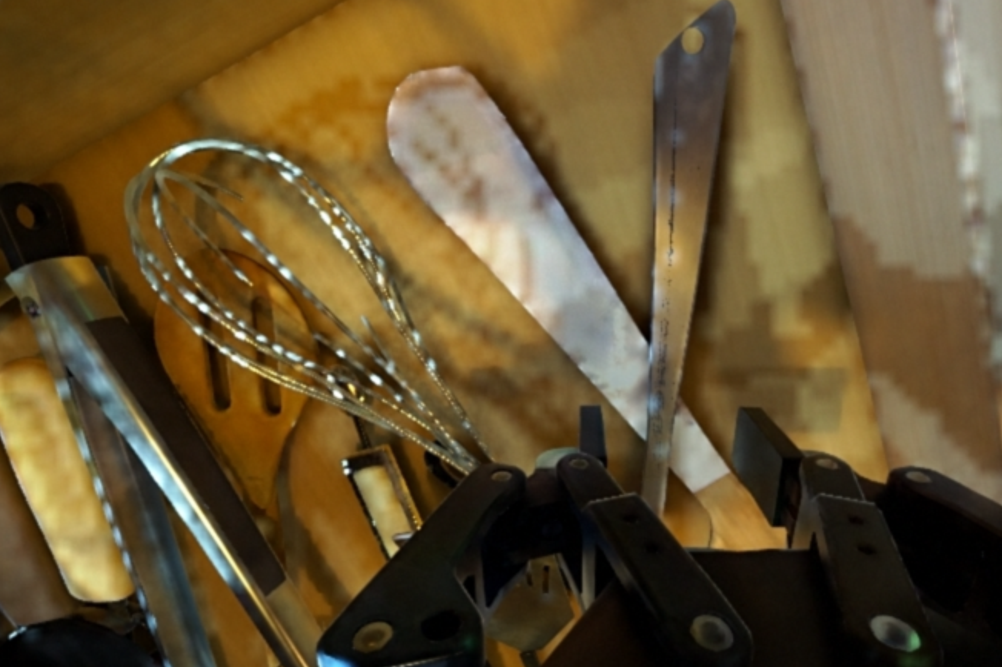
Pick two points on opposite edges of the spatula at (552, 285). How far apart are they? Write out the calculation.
Actual size ≈ 14.1 cm
Endpoints: (405, 79), (646, 416)
Size in pixels = sqrt((646 - 405)^2 + (416 - 79)^2) = 414 px
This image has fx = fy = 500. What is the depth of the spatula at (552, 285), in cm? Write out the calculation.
Distance = focal length * actual size / size in pixels = 500 * 14.1 / 414 = 17.0 cm
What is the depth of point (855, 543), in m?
0.087
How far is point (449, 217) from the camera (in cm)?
17.1
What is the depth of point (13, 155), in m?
0.153
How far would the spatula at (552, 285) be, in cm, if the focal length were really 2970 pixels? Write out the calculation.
Distance = focal length * actual size / size in pixels = 2970 * 14.1 / 414 = 101.2 cm
